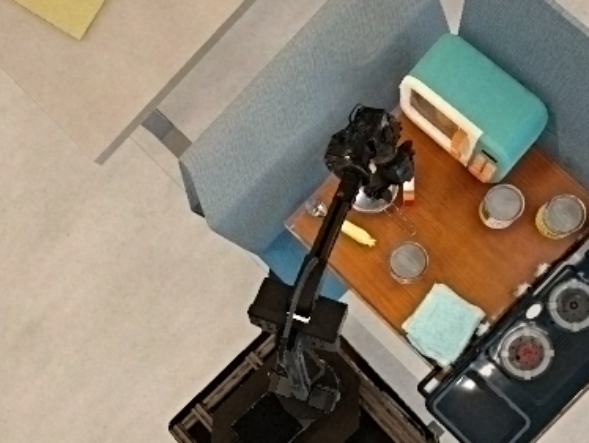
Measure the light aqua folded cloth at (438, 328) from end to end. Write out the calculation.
Actual size ≈ 11.9 cm
Edge pixels: (422, 352), (460, 298)
Apparent size = sqrt((460 - 422)^2 + (352 - 298)^2) = 66 px
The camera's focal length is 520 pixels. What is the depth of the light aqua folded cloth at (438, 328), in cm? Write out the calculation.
Distance = focal length * actual size / apparent size = 520 * 11.9 / 66 = 93.8 cm
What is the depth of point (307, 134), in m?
0.94
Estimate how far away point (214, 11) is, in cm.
98.1
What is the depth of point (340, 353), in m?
0.95
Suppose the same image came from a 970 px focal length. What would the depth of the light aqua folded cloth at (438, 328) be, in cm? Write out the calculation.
Distance = focal length * actual size / apparent size = 970 * 11.9 / 66 = 174.9 cm
